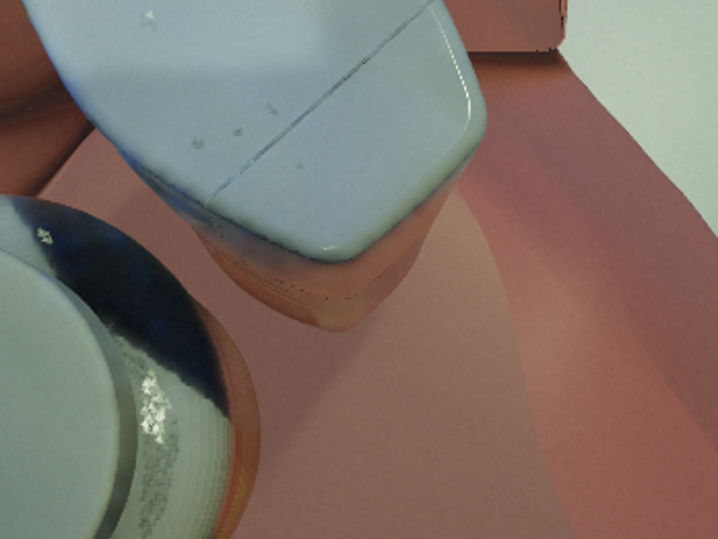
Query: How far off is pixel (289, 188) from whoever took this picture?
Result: Approx. 112 millimeters.
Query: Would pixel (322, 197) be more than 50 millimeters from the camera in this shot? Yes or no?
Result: Yes.
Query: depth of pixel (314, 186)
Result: Approx. 112 millimeters.
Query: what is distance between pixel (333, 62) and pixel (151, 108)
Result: Approx. 15 millimeters.
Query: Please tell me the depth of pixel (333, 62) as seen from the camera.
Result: Approx. 113 millimeters.
